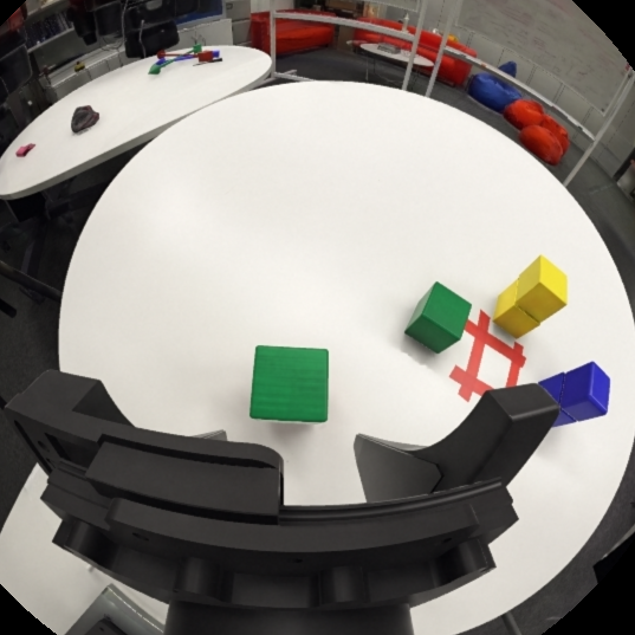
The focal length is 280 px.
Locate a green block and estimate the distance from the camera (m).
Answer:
(274, 399), 0.172 m

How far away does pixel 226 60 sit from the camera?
0.70 meters

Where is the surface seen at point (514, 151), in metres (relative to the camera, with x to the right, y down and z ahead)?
(0.578, -0.461, 0.571)

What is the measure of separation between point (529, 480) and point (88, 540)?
0.41m

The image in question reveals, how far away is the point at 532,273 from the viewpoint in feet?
0.86

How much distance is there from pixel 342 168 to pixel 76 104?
3.906 ft

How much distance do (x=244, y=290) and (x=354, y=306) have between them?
0.415ft

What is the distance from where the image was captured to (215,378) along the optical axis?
0.27 metres

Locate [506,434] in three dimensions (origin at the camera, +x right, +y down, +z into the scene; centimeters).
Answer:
(3.9, 2.4, 4.6)

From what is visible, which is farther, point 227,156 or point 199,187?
point 227,156

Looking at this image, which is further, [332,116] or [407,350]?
[332,116]

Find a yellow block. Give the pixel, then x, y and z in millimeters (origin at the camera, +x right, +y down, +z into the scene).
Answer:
(538,283), at (243, -34, 241)

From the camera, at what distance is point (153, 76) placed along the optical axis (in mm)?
651

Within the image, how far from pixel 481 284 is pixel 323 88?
655 mm

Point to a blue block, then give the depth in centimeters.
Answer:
(594,394), 19.0 centimeters

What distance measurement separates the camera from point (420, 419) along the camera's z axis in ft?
0.89

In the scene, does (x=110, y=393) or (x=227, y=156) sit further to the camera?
(x=227, y=156)

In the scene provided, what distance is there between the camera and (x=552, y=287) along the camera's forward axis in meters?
0.24

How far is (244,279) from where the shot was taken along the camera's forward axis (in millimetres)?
319

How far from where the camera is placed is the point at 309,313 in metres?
0.31
